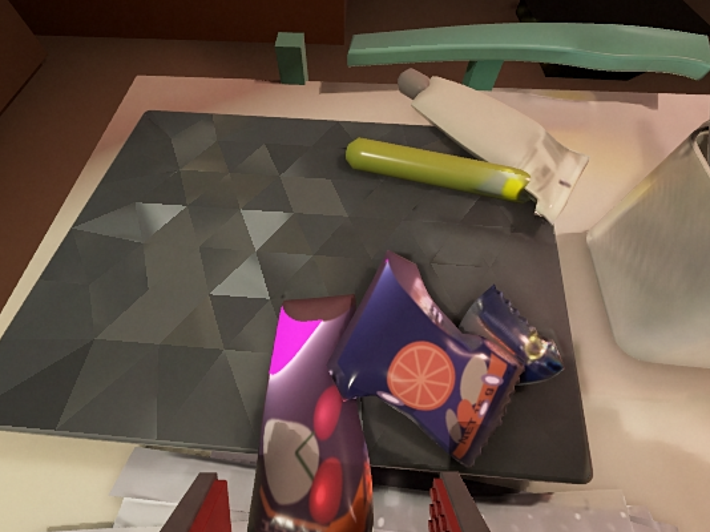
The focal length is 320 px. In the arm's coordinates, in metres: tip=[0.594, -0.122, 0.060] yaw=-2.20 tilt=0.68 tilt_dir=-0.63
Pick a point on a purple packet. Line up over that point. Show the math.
Purple packet: at (305, 446)
Where the gripper would land: (331, 497)
Error right in the image ≈ -0.009 m
Error up in the image ≈ 0.014 m
Image right, in the arm's axes = (cos(yaw), sin(yaw)) = (cos(-2.20), sin(-2.20)) = (-0.589, -0.808)
Image up, in the arm's axes = (-sin(yaw), cos(yaw)) = (0.808, -0.589)
Move = error right × image right + error up × image up = -0.009 × (-0.589, -0.808) + 0.014 × (0.808, -0.589) = (0.017, -0.001) m
Goal = tip + move = (0.594, -0.122) + (0.017, -0.001) = (0.611, -0.123) m
Distance to move = √(0.017² + (-0.001)²) = 0.017 m
Already lined up (within 0.02 m)? 0.017 < 0.02, so yes
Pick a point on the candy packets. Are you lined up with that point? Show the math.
Candy packets: at (451, 407)
Where the gripper would land: (331, 497)
Error right in the image ≈ 0.044 m
Error up in the image ≈ 0.027 m
Image right, in the arm's axes = (cos(yaw), sin(yaw)) = (cos(-2.20), sin(-2.20)) = (-0.589, -0.808)
Image up, in the arm's axes = (-sin(yaw), cos(yaw)) = (0.808, -0.589)
Move = error right × image right + error up × image up = 0.044 × (-0.589, -0.808) + 0.027 × (0.808, -0.589) = (-0.004, -0.051) m
Goal = tip + move = (0.594, -0.122) + (-0.004, -0.051) = (0.590, -0.173) m
Distance to move = √((-0.004)² + (-0.051)²) = 0.051 m
Lined up (within 0.02 m)? 0.051 ≥ 0.02, so no
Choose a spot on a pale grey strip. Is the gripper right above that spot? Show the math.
Pale grey strip: at (516, 511)
Where the gripper would land: (331, 497)
Error right in the image ≈ 0.083 m
Error up in the image ≈ -0.012 m
Image right, in the arm's axes = (cos(yaw), sin(yaw)) = (cos(-2.20), sin(-2.20)) = (-0.589, -0.808)
Image up, in the arm's axes = (-sin(yaw), cos(yaw)) = (0.808, -0.589)
Move = error right × image right + error up × image up = 0.083 × (-0.589, -0.808) + (-0.012) × (0.808, -0.589) = (-0.059, -0.060) m
Goal = tip + move = (0.594, -0.122) + (-0.059, -0.060) = (0.535, -0.182) m
Distance to move = √((-0.059)² + (-0.060)²) = 0.084 m
Lined up (within 0.02 m)? 0.084 ≥ 0.02, so no
